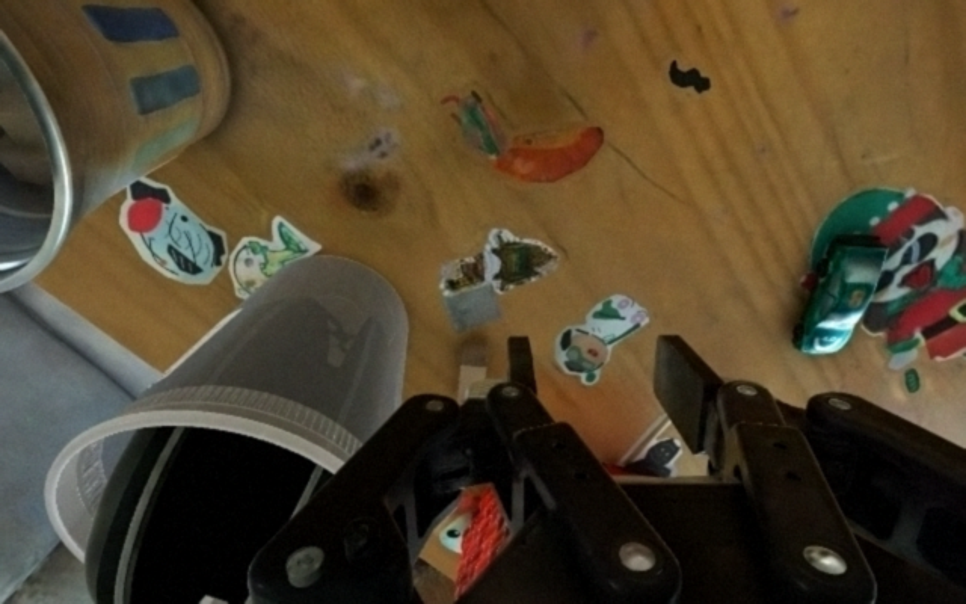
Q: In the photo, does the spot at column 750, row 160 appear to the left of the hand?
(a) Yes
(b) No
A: b
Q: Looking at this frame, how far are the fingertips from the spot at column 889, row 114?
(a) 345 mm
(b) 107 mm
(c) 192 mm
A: c
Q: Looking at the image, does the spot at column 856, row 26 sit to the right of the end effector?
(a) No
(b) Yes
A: b
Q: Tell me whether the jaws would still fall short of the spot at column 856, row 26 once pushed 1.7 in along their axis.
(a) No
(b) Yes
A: b
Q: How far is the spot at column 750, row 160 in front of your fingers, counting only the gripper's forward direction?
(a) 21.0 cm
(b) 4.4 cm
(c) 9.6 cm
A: c
